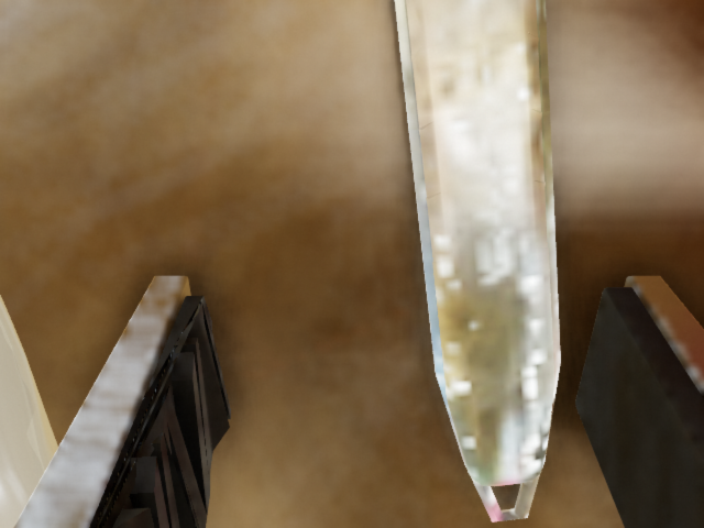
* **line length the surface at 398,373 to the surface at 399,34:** 46 mm
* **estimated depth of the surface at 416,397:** 95 mm
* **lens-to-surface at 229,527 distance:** 102 mm
